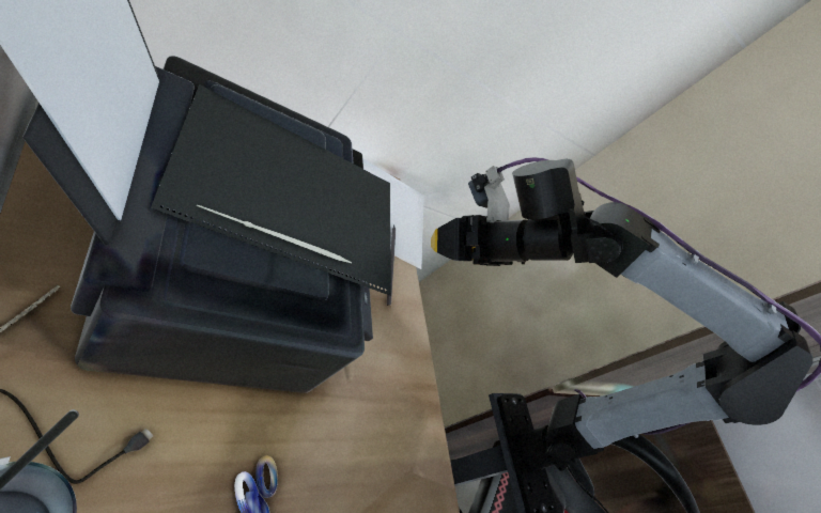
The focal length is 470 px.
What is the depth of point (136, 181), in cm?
48.3
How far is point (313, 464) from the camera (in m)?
0.597
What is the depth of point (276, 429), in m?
0.590
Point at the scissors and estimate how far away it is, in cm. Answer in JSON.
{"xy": [254, 506], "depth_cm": 52.4}
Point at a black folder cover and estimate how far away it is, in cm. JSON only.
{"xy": [290, 197], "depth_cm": 59.9}
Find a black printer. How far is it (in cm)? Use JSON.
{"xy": [270, 323], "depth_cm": 50.2}
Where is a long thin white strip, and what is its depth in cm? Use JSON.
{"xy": [304, 245], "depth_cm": 57.0}
